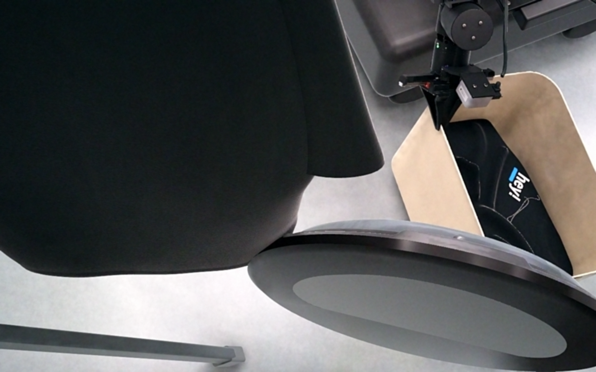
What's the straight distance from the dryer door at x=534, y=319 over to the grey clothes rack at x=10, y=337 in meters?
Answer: 0.60
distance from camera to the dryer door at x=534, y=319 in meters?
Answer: 0.98
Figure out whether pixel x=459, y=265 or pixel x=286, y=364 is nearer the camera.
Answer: pixel x=459, y=265
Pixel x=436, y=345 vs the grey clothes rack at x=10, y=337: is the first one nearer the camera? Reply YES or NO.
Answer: NO
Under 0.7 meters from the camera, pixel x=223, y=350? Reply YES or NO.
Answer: NO
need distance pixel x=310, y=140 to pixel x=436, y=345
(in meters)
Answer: 0.60
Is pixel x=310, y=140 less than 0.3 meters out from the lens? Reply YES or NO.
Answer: NO
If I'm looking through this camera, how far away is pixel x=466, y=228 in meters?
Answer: 1.36
